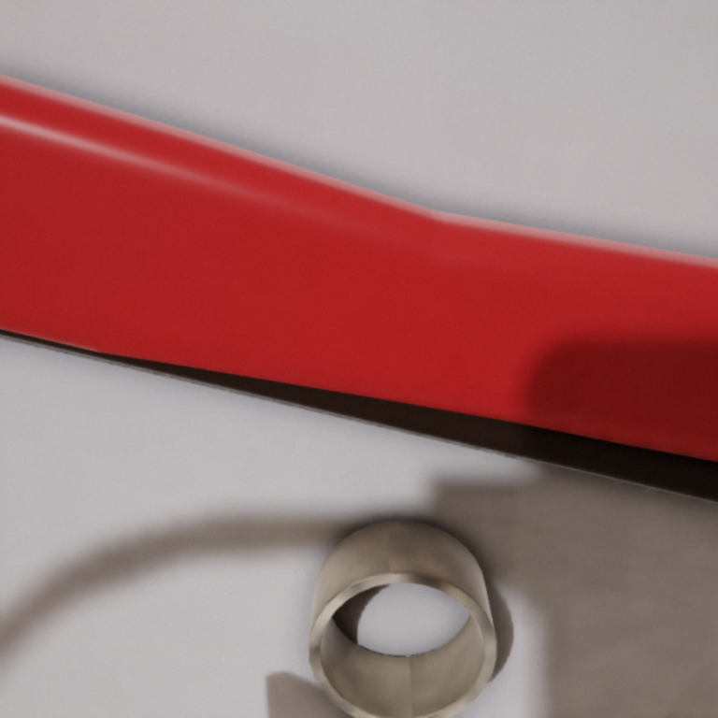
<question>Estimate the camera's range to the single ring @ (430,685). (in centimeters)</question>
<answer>12.2</answer>
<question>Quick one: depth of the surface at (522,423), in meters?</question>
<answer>0.101</answer>
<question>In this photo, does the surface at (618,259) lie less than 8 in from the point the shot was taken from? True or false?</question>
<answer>true</answer>
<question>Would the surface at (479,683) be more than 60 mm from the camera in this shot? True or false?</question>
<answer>true</answer>
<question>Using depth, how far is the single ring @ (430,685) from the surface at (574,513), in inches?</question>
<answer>1.3</answer>
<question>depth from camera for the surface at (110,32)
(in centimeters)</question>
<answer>10.1</answer>
